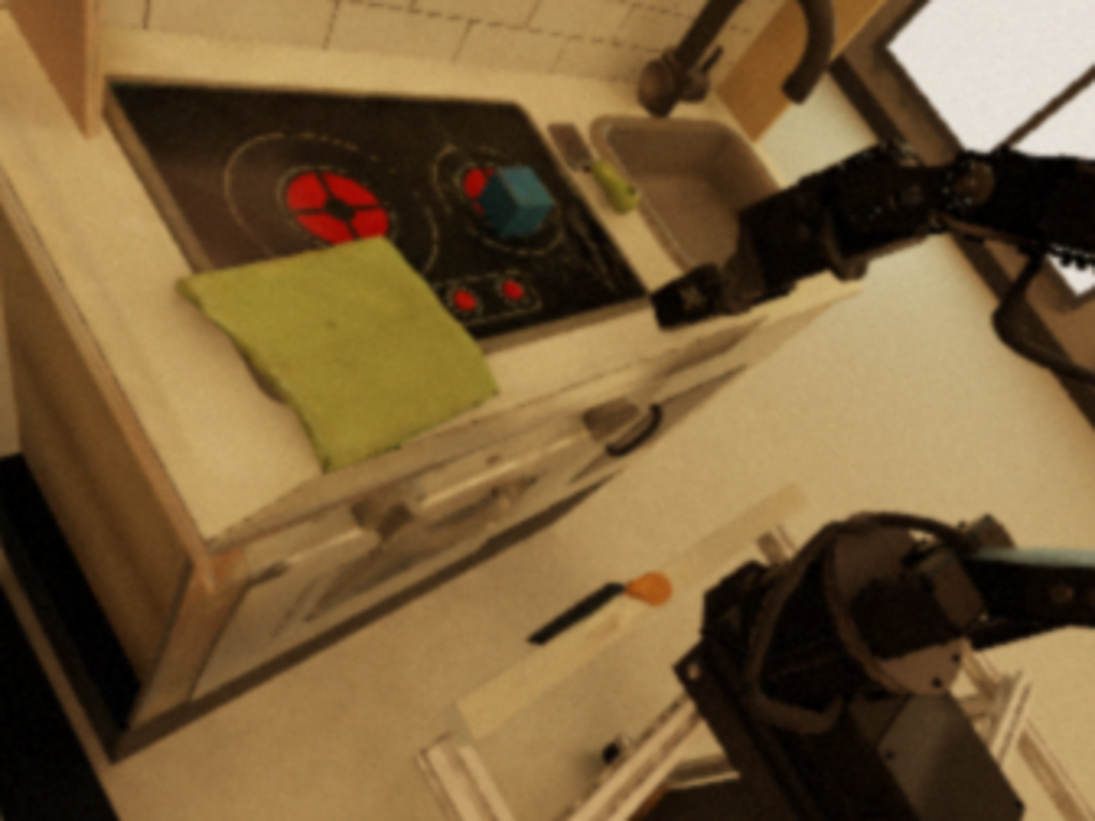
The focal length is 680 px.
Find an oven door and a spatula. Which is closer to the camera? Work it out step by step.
Oven door: at (428, 542), depth ≈ 47.8 cm
Spatula: at (581, 154), depth ≈ 54.3 cm
Compare the depths: 47.8 < 54.3
Answer: oven door
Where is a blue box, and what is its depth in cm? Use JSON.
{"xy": [523, 213], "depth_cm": 42.9}
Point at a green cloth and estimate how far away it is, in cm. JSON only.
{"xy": [314, 327], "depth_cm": 32.3}
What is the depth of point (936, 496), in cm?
202.0
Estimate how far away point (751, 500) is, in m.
1.529
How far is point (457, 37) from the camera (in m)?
0.490
